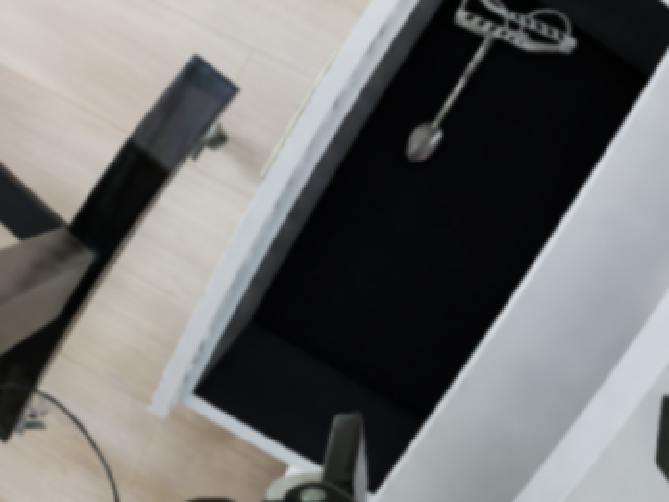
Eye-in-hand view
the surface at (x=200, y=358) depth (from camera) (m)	0.488
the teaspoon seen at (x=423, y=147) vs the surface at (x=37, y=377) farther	surface at (x=37, y=377)
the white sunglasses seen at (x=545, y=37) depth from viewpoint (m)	0.579
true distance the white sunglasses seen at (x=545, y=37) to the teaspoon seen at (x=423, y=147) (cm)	17.0
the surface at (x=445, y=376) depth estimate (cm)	67.3
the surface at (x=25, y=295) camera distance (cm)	56.4
